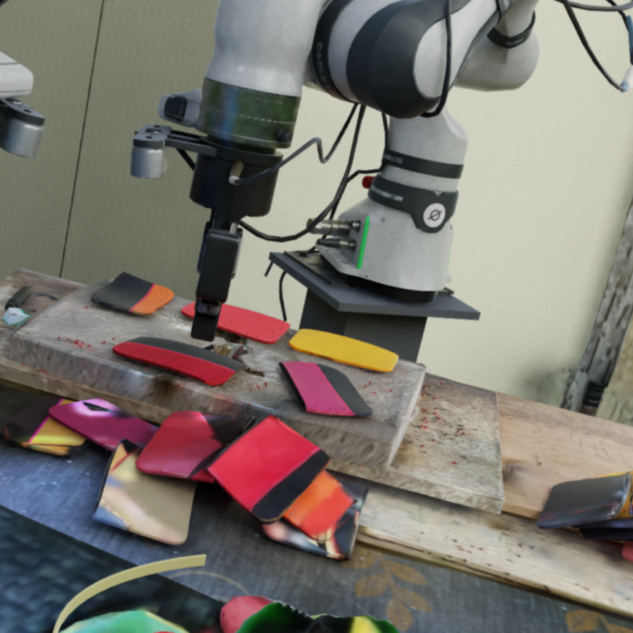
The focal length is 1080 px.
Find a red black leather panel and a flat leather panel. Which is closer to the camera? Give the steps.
Red black leather panel: at (265, 485), depth ~ 84.8 cm
Flat leather panel: at (315, 396), depth ~ 100.1 cm
Depths: 84.8 < 100.1
Answer: red black leather panel
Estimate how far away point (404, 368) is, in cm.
115.4
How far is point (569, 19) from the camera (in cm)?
193.4
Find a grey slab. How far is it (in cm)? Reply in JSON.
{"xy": [474, 449], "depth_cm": 104.2}
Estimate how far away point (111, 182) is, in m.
2.168
